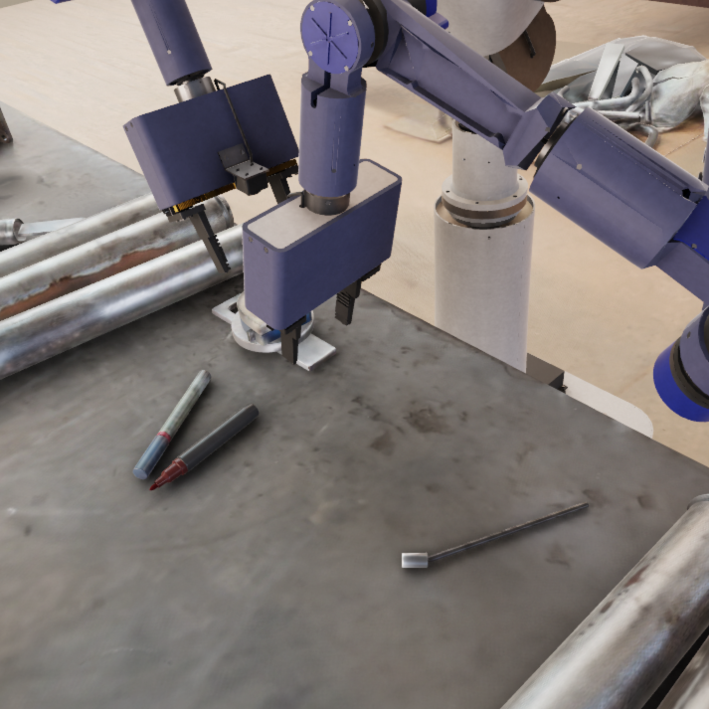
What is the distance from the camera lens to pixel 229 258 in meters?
0.849

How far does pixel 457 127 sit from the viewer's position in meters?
1.092

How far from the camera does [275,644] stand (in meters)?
0.506

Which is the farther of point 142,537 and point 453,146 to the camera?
point 453,146

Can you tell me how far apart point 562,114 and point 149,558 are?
439 millimetres

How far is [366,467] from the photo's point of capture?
62.7cm

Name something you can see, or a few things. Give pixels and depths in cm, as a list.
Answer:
- dark grey marker [248,413]: 67.4 cm
- flat steel plate [309,351]: 75.0 cm

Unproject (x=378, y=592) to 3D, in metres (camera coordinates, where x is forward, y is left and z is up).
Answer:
(0.532, -0.017, -0.171)

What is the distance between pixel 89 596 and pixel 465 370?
1.259 ft

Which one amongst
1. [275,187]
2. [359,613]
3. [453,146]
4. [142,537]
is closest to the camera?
[359,613]

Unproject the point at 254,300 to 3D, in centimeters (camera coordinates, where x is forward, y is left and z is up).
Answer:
(60.5, 8.2, 4.4)

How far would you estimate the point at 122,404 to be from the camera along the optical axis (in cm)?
72.1

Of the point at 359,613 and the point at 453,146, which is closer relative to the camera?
the point at 359,613

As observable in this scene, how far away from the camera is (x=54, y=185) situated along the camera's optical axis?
114.7 cm

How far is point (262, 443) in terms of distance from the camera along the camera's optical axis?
0.661 meters

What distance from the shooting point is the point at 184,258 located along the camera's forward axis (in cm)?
82.8

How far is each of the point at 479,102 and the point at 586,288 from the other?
2006 millimetres

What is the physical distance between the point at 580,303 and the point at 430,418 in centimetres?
179.3
